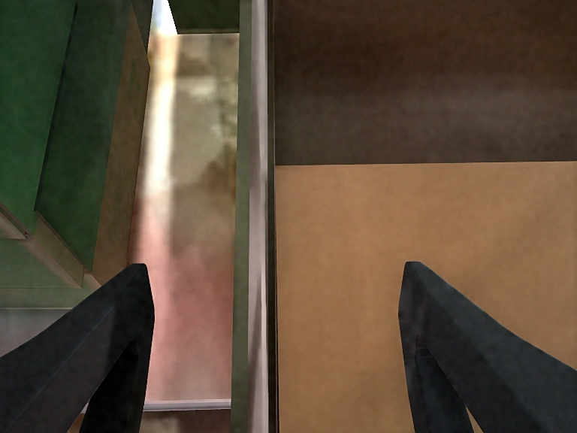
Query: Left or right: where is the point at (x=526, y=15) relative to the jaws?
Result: Right, judging by the image.
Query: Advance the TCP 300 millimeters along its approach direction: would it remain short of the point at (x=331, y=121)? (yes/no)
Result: No
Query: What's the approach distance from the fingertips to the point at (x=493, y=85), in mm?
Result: I'd say 136 millimeters.
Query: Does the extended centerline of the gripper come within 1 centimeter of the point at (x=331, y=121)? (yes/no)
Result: No
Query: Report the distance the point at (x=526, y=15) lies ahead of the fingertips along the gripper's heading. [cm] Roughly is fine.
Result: It's 17 centimeters.
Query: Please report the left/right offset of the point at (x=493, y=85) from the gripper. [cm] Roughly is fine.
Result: About 9 centimeters right, I think.
